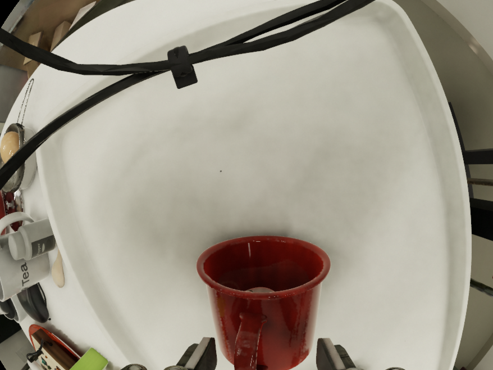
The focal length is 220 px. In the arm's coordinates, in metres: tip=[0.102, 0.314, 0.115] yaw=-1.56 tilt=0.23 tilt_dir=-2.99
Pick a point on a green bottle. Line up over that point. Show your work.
Green bottle: pixel (95, 366)
Spot straight below the gripper: (266, 315)
Gap right in the picture: about -0.262 m
Gap up in the picture: about -0.165 m
Picture right, in the arm's axes = (cos(yaw), sin(yaw)) = (cos(-1.56), sin(-1.56)) = (0.011, -1.000)
Picture up, in the arm's axes = (-sin(yaw), cos(yaw)) = (1.000, 0.011)
Move = gap right * picture right + gap up * picture up = -0.262 * (0.011, -1.000) + (-0.165) * (1.000, 0.011) = (-0.168, 0.260) m
New position = tip + move = (0.102, 0.314) + (-0.168, 0.260) = (-0.066, 0.574) m
Distance to move = sqrt((-0.168)^2 + 0.260^2) = 0.310 m
Lined up before moving (within 0.02 m)? 0.310 >= 0.02, so no
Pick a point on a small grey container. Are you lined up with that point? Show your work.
Small grey container: pixel (33, 238)
Spot straight below the gripper: (266, 315)
Gap right in the picture: about -0.279 m
Gap up in the picture: about 0.043 m
Picture right, in the arm's axes = (cos(yaw), sin(yaw)) = (cos(-1.56), sin(-1.56)) = (0.011, -1.000)
Picture up, in the arm's axes = (-sin(yaw), cos(yaw)) = (1.000, 0.011)
Move = gap right * picture right + gap up * picture up = -0.279 * (0.011, -1.000) + 0.043 * (1.000, 0.011) = (0.040, 0.279) m
New position = tip + move = (0.102, 0.314) + (0.040, 0.279) = (0.142, 0.593) m
Distance to move = sqrt(0.040^2 + 0.279^2) = 0.282 m
Lined up (within 0.02 m)? 0.282 >= 0.02, so no
